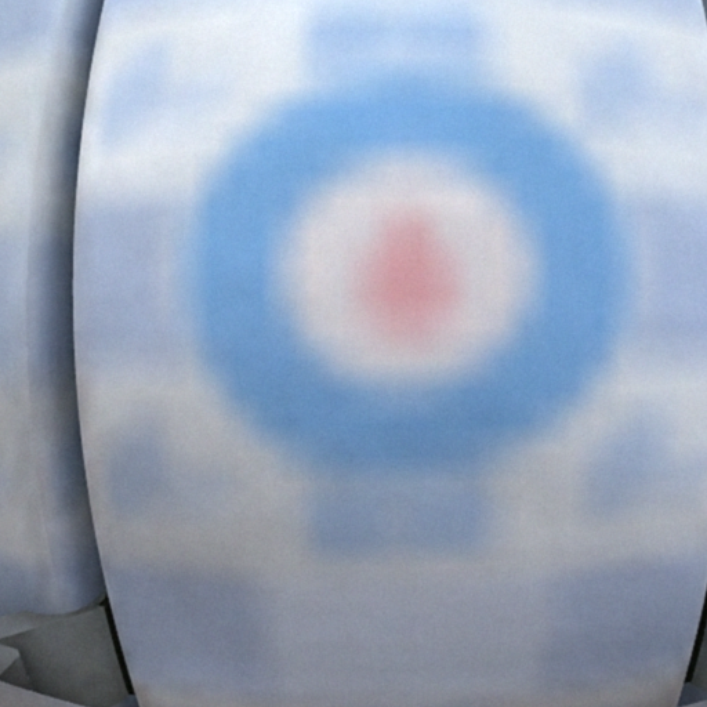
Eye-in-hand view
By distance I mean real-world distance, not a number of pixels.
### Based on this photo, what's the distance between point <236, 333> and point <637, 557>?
5.6 centimeters

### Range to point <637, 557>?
5.7 centimeters

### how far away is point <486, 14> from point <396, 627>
7.5 centimeters

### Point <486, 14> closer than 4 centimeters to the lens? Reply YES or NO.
NO

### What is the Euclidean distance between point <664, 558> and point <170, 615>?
6.5 centimeters

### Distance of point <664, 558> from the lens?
5.6 centimeters

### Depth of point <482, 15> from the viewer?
5.3 centimeters

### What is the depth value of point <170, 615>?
6.3 centimeters

